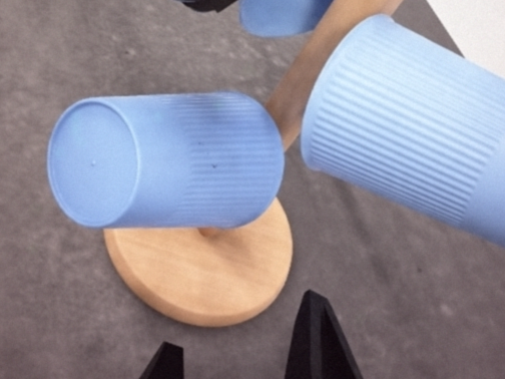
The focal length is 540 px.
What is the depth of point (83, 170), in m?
0.248
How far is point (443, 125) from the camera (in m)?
0.219
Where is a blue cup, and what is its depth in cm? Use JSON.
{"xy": [95, 181], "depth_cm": 24.4}
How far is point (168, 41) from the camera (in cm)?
56.0
